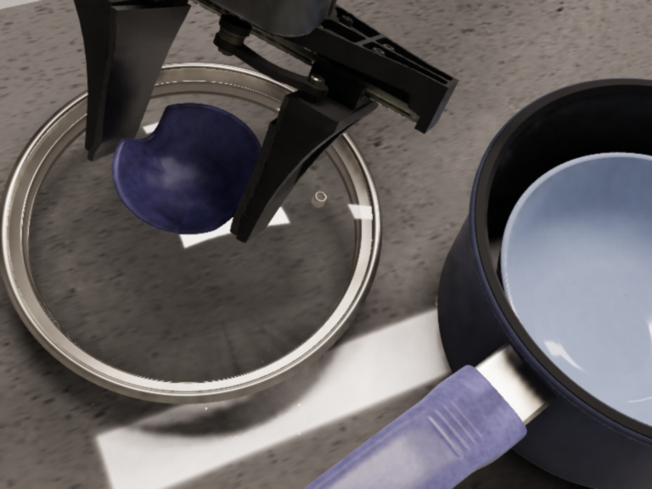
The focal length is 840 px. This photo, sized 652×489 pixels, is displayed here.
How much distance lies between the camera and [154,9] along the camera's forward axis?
1.025 feet

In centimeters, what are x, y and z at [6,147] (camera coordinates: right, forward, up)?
(-15.8, 41.3, 4.8)

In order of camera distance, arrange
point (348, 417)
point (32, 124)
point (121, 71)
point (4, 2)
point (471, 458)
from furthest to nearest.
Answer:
point (4, 2), point (32, 124), point (348, 417), point (121, 71), point (471, 458)

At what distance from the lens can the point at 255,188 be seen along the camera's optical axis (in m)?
0.306

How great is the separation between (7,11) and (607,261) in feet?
1.121

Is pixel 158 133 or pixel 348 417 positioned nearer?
pixel 158 133

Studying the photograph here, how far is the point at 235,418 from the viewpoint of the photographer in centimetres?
36.1

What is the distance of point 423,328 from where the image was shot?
0.393 metres

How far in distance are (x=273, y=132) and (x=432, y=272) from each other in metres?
0.148

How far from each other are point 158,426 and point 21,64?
210 millimetres

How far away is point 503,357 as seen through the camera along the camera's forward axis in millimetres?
314

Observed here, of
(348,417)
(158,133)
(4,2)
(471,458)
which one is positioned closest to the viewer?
(471,458)

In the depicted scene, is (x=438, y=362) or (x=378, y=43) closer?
(x=378, y=43)

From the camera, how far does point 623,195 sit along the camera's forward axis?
1.310 feet

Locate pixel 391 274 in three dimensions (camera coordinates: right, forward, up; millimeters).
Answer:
(32, 405, -15)

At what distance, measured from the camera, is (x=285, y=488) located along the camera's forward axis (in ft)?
1.147

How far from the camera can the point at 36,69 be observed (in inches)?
17.23

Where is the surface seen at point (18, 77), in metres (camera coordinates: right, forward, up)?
(-0.160, 0.434, 0.086)

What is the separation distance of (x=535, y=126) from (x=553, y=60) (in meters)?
0.145

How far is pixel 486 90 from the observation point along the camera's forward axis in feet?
1.537

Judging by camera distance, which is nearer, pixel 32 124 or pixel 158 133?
pixel 158 133

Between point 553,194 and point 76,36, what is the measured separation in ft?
0.864

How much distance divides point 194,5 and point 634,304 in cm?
28.5
